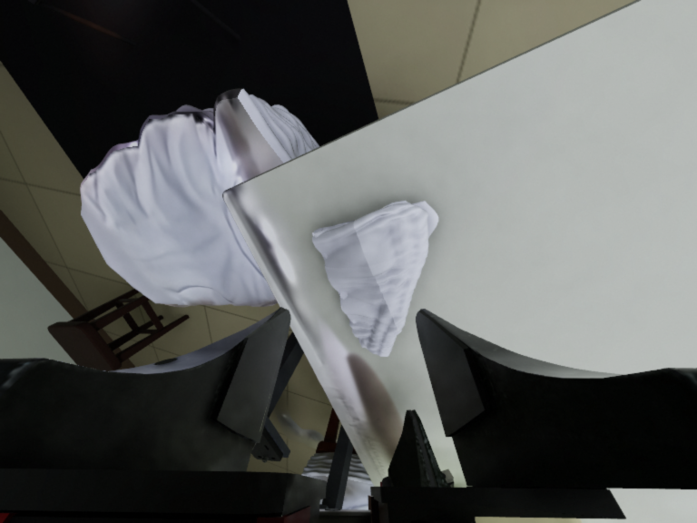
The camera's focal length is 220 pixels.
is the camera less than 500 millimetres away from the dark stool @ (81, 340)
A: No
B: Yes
A
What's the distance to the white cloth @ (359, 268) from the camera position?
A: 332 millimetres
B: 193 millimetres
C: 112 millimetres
B
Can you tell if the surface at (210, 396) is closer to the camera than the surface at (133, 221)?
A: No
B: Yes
B
